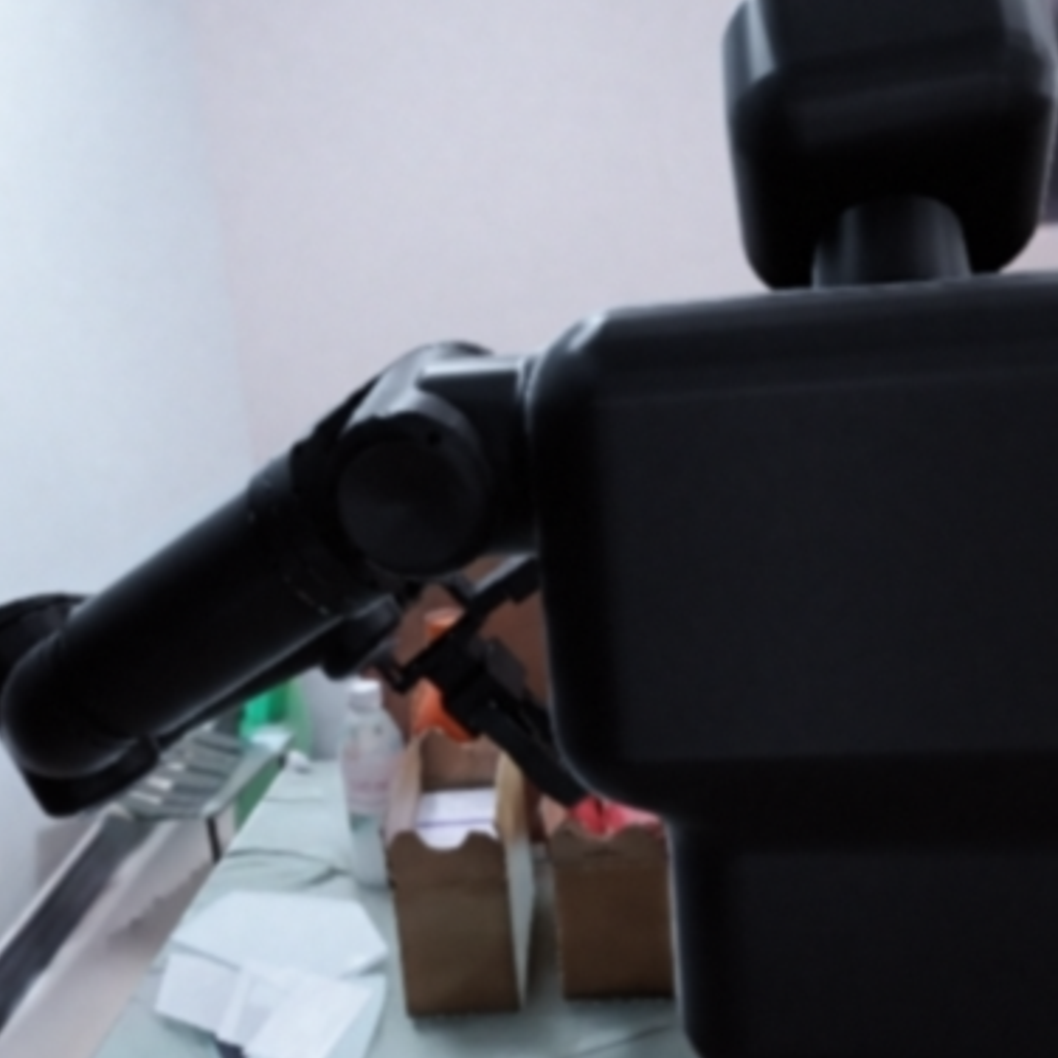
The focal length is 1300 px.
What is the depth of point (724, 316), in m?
0.535
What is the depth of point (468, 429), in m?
0.596
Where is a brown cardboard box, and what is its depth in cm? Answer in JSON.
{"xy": [479, 910], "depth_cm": 115.9}
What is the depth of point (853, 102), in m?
0.564
